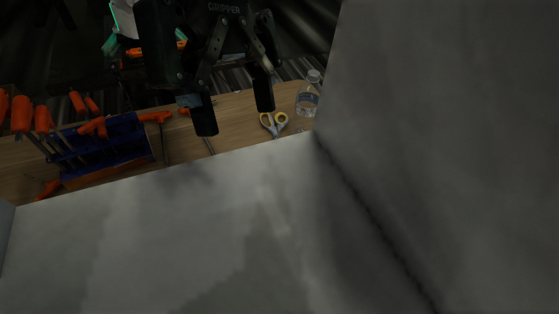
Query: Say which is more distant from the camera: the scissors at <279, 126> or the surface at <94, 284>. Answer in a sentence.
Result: Comparing how far the scissors at <279, 126> and the surface at <94, 284> are from the camera, the farther is the scissors at <279, 126>.
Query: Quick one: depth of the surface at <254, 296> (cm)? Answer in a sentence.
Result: From where the picture was taken, the surface at <254, 296> is about 18.6 cm away.
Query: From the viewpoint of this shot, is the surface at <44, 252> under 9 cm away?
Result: No
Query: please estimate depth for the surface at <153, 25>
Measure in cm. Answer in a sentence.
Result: The estimated depth of the surface at <153, 25> from the camera is 16.7 cm.
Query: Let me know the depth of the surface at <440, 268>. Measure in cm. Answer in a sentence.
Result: From where the picture was taken, the surface at <440, 268> is about 17.4 cm away.
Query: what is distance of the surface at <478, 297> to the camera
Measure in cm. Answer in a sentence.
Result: Relative to the camera, the surface at <478, 297> sits at a depth of 15.3 cm.
